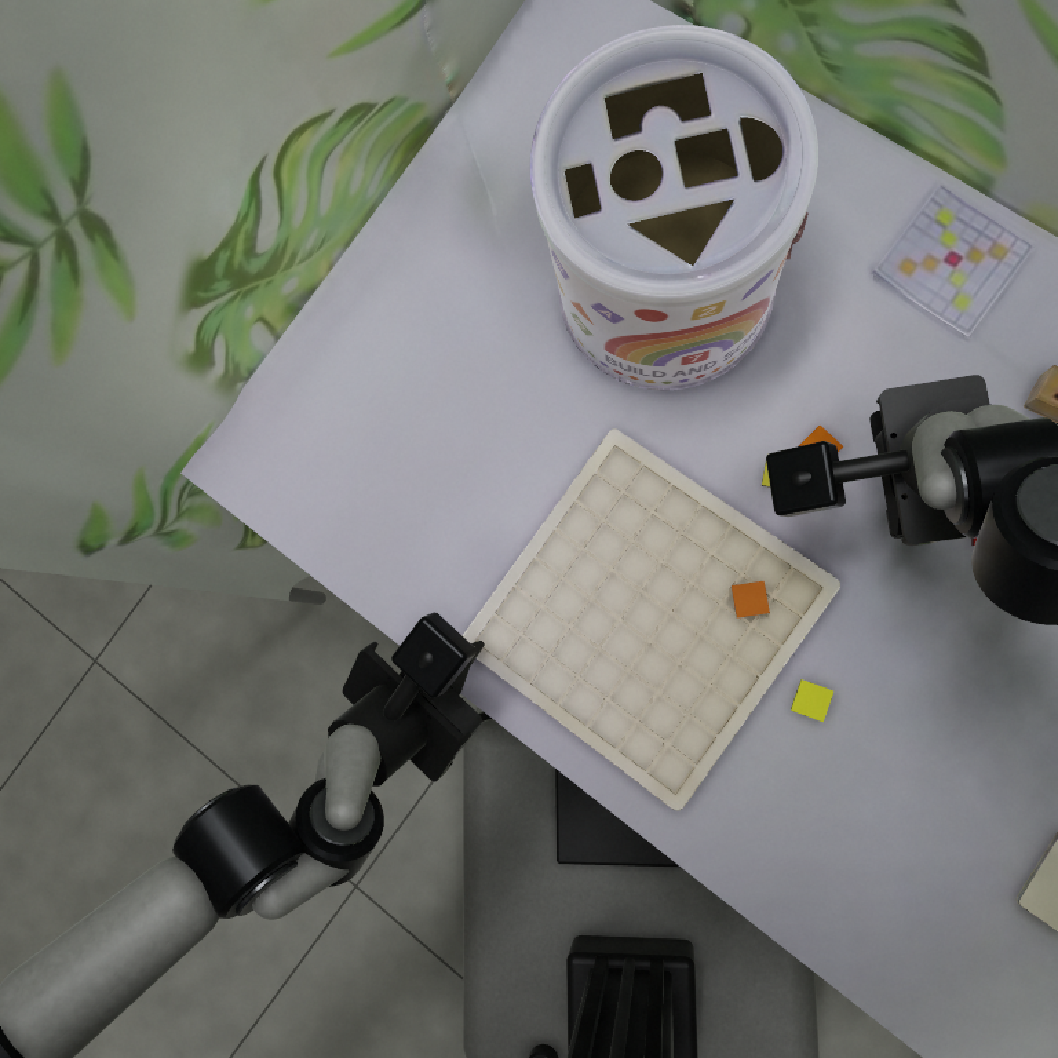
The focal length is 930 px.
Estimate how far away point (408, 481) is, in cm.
80.5
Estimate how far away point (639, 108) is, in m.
0.673
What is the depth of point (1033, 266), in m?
0.749
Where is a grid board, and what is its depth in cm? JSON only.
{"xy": [667, 565], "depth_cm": 75.6}
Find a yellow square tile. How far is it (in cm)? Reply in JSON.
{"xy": [806, 704], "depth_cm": 72.8}
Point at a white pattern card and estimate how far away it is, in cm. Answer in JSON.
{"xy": [960, 251], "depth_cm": 75.8}
